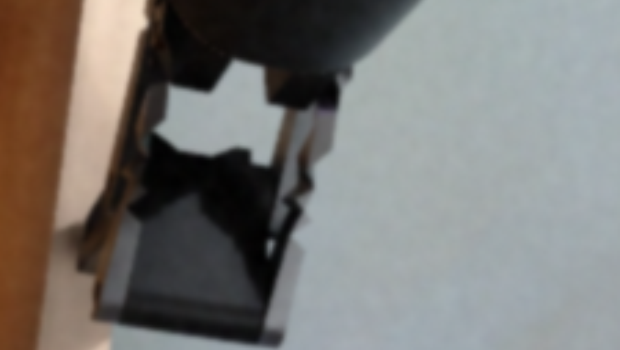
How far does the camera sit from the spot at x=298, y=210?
about 278 mm

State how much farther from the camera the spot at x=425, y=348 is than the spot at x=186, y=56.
about 147 mm

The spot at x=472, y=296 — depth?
about 414 mm

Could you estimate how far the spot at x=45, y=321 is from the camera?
about 333 mm

